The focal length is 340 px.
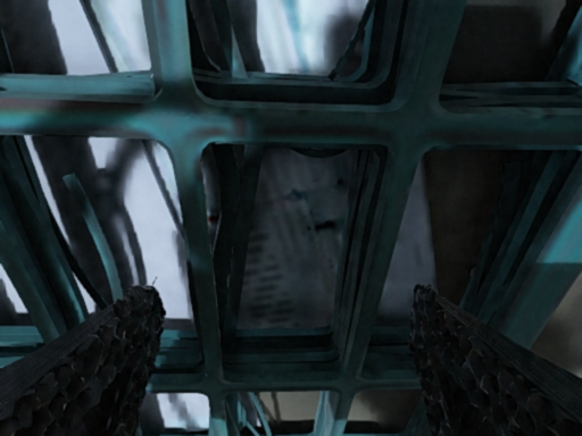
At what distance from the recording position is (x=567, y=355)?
5.92 inches

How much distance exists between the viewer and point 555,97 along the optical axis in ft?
0.233

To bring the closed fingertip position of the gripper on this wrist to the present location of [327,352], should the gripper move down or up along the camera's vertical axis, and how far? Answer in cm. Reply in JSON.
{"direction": "down", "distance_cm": 2.2}

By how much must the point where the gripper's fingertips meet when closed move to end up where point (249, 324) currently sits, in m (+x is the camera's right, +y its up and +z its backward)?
(-0.015, -0.018, -0.037)

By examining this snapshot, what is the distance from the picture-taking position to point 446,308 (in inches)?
3.19

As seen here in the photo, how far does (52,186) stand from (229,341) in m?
0.074

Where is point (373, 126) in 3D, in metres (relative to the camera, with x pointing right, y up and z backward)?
(0.016, 0.017, -0.063)

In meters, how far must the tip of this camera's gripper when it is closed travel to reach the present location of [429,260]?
0.054

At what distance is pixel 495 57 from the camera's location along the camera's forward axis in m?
0.084

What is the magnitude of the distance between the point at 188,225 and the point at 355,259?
0.043 meters

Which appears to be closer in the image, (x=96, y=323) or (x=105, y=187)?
(x=96, y=323)

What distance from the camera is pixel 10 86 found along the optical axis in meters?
0.067

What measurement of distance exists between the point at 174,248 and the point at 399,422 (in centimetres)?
15.9

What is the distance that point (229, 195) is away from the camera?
3.50 inches

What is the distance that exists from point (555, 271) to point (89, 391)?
0.111 metres

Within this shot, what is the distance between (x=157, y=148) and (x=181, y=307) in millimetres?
61

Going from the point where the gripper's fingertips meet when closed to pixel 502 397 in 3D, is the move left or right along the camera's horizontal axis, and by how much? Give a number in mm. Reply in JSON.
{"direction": "right", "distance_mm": 38}

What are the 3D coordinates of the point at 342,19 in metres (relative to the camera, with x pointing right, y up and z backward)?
(0.012, 0.046, -0.078)

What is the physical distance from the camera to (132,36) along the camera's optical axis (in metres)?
0.080

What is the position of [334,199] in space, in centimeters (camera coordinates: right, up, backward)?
(1.4, 0.6, -10.4)

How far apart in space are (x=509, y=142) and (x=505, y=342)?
3.9 centimetres

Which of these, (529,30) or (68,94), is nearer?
(68,94)

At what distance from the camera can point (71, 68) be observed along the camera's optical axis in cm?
8.1

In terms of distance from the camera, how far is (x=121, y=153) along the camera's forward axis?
92 millimetres

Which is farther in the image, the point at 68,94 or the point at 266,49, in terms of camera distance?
the point at 266,49
